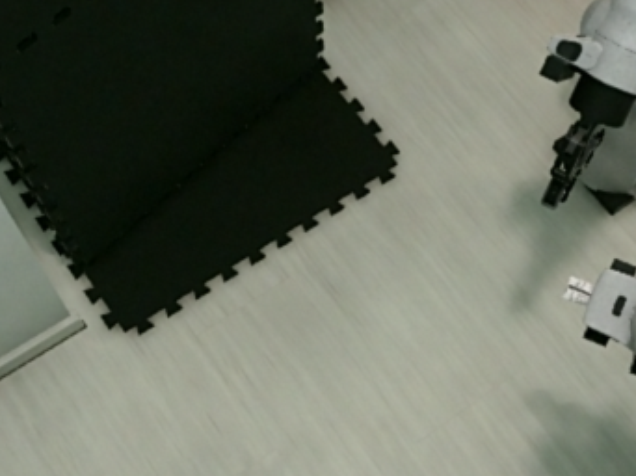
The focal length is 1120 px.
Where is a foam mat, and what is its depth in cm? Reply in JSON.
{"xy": [253, 209], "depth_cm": 196.7}
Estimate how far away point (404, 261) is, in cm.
195.3
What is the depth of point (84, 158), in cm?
166.6
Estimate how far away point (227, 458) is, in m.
1.79
